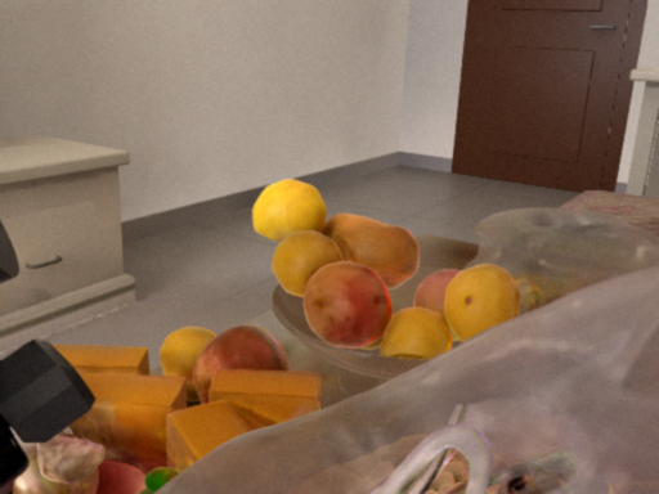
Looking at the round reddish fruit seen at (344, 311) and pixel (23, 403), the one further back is the round reddish fruit seen at (344, 311).
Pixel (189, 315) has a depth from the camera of 79.7 inches.
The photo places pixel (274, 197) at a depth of 29.8 inches.
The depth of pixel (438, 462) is 11.8 inches.
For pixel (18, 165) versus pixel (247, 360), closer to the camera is pixel (247, 360).
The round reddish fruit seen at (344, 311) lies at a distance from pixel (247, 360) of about 4.0 inches.
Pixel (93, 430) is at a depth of 20.7 inches.
